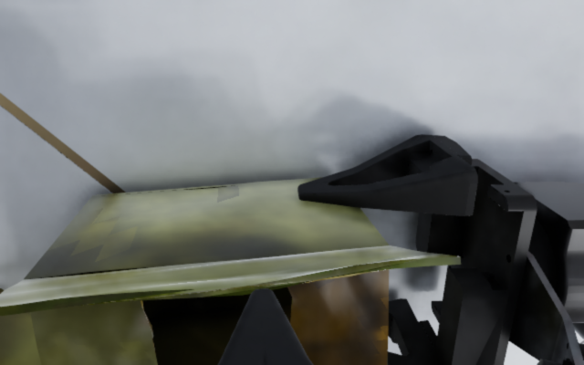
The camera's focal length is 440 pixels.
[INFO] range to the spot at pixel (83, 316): 6.3 inches
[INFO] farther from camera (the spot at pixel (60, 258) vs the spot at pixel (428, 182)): the spot at pixel (428, 182)
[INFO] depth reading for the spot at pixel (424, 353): 9.3 inches
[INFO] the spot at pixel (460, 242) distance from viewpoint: 9.9 inches
